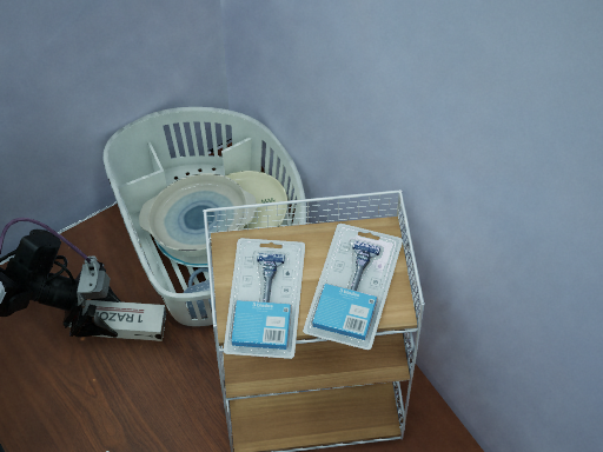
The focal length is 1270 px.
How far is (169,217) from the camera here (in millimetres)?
2415

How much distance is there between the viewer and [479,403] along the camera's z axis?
2110 millimetres

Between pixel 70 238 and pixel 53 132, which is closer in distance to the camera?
pixel 53 132

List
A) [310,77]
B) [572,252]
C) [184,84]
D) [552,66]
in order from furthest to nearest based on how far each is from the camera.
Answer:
[184,84] → [310,77] → [572,252] → [552,66]

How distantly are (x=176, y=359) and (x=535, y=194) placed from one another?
0.95m

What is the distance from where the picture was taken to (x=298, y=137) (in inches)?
88.51

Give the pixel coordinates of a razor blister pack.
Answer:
(369, 279)

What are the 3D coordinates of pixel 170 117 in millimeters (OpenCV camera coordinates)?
(-248, -206, 2405)

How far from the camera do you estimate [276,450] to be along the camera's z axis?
2.20 m

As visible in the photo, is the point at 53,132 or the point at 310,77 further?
the point at 53,132

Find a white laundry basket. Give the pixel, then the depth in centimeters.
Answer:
(148, 170), 249.5 centimeters

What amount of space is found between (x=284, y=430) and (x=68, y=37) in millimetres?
764

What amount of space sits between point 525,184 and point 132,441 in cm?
96.9

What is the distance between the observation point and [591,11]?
126.5 cm

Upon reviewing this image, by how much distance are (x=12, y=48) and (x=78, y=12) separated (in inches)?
4.78

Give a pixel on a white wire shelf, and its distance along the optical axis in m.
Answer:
(410,277), 1.912 m

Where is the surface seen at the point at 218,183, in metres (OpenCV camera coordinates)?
(-0.159, -0.083, 2.446)

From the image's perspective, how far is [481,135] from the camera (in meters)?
1.62

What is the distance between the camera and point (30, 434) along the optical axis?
2.24m

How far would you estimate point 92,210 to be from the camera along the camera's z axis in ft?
8.31
